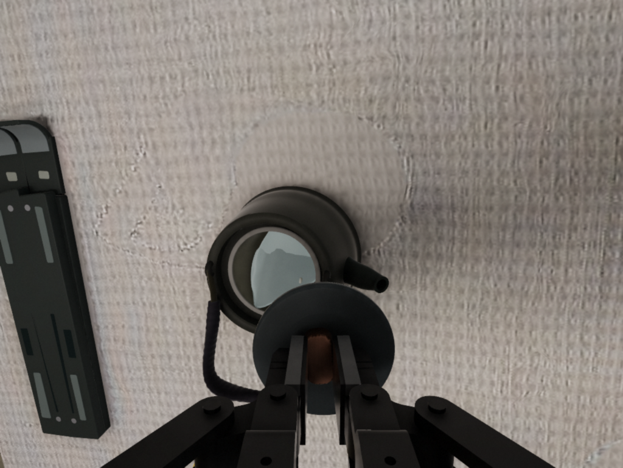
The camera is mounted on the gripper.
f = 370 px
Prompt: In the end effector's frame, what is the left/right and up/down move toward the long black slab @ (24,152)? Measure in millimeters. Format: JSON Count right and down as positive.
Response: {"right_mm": -229, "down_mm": -88}

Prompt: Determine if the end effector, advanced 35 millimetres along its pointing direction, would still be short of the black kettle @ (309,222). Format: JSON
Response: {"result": true}

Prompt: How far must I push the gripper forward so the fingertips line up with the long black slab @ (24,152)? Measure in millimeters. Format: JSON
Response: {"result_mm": 162}

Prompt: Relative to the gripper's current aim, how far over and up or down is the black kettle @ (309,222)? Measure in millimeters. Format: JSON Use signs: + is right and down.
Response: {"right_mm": -5, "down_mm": -45}

